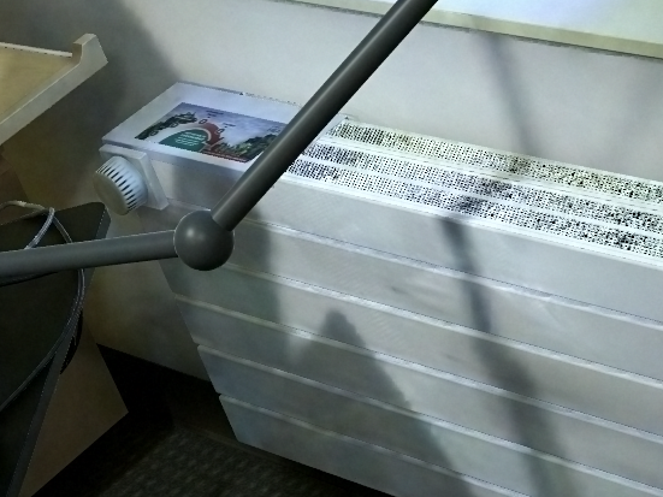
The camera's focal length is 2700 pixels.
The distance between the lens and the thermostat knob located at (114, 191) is 3.04 meters.
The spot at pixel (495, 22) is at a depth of 2.60 meters.
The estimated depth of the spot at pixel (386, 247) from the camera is 2.78 meters.
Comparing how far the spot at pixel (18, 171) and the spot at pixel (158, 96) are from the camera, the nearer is the spot at pixel (158, 96).
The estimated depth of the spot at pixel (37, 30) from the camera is 3.34 meters.
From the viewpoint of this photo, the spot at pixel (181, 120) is 3.05 meters away.
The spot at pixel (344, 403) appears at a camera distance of 3.04 meters.
